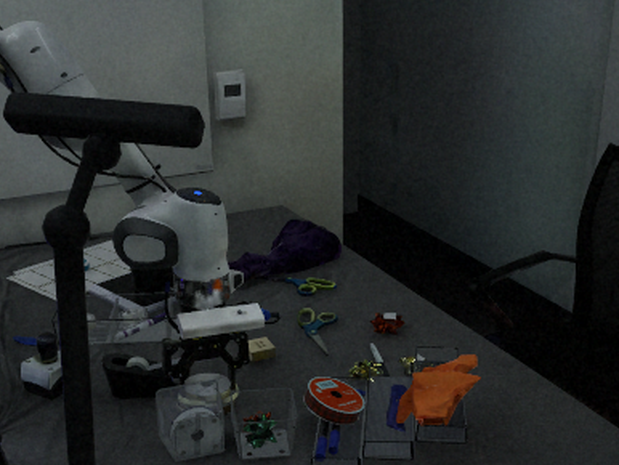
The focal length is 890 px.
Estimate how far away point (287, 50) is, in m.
2.389
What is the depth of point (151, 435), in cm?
145.8
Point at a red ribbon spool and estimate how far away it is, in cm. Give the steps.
Pixel: (331, 395)
Edges: (306, 389), (360, 412)
Apparent size = √((360 − 306)² + (412 − 389)²) = 59 px
Actual size ≈ 9.5 cm
Depth = focal length × actual size / apparent size = 890 × 9.5 / 59 = 143.3 cm
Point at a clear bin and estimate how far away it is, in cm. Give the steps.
Pixel: (199, 411)
Edges: (183, 385), (198, 456)
Apparent size = √((198 − 183)² + (456 − 385)²) = 73 px
Actual size ≈ 11.4 cm
Depth = focal length × actual size / apparent size = 890 × 11.4 / 73 = 139.0 cm
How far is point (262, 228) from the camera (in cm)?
237.8
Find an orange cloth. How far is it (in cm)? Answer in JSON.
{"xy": [449, 384], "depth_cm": 132.7}
